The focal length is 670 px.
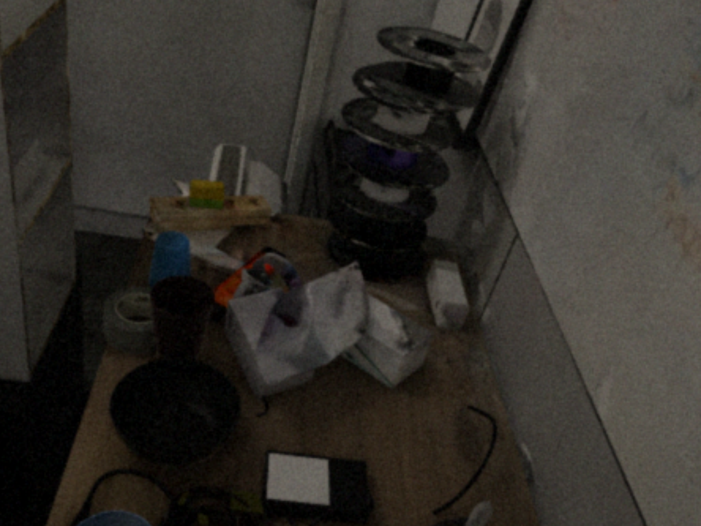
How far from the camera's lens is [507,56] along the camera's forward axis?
1.320m

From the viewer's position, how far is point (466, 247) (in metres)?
1.419

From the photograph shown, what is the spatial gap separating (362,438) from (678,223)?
501 mm

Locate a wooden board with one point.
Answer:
(232, 214)

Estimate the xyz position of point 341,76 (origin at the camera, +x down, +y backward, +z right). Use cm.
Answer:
(-57.9, -212.3, -3.0)

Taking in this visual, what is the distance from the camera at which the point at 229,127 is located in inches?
91.96

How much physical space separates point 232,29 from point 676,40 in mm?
1608

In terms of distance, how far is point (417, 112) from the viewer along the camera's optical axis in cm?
110.5

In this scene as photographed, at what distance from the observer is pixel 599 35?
99.4 cm

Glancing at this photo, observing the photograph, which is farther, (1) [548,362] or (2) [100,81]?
(2) [100,81]

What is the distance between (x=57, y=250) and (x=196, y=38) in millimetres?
1038

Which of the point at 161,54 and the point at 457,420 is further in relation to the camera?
the point at 161,54

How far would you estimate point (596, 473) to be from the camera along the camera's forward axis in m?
0.821

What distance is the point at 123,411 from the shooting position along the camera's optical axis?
0.887m

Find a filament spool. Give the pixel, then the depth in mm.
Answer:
(373,259), 1333 mm

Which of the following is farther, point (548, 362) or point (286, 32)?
point (286, 32)

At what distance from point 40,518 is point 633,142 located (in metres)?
1.367

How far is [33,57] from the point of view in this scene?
3.791 ft

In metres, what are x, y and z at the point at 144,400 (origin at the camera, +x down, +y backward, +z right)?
(0.193, -0.922, -0.289)

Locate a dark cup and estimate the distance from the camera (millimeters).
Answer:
(177, 334), 924 millimeters
